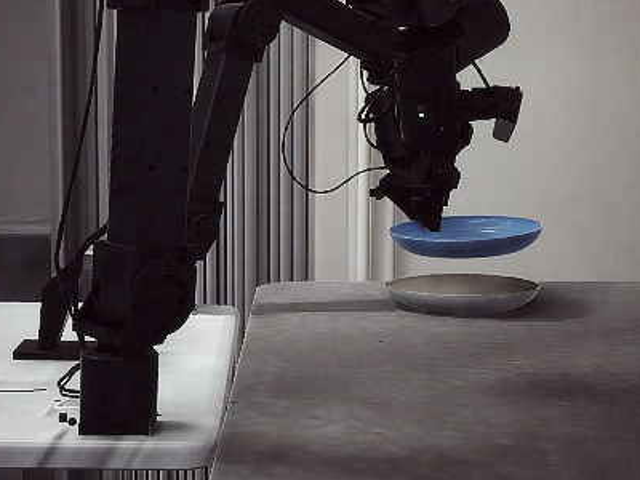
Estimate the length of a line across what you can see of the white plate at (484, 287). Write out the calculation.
Actual size: about 18.5 cm
Opposite edges: (390, 293), (537, 293)
Size in the image = 537 - 390 = 147 px
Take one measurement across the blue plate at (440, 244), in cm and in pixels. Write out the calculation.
Actual size: about 18.2 cm
Opposite edges: (392, 237), (537, 237)
Size in the image = 537 - 392 = 145 px
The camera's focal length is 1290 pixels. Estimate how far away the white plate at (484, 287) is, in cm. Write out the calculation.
Distance = focal length * actual size / size in the image = 1290 * 18.5 / 147 = 162.3 cm
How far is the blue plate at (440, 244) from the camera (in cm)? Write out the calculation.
Distance = focal length * actual size / size in the image = 1290 * 18.2 / 145 = 161.9 cm
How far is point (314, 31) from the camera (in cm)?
172.1
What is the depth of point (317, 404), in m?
1.145
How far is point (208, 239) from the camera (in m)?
1.610
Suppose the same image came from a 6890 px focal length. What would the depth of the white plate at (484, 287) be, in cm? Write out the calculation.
Distance = focal length * actual size / size in the image = 6890 * 18.5 / 147 = 867.1 cm
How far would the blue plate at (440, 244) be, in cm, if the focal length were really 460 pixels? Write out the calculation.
Distance = focal length * actual size / size in the image = 460 * 18.2 / 145 = 57.7 cm
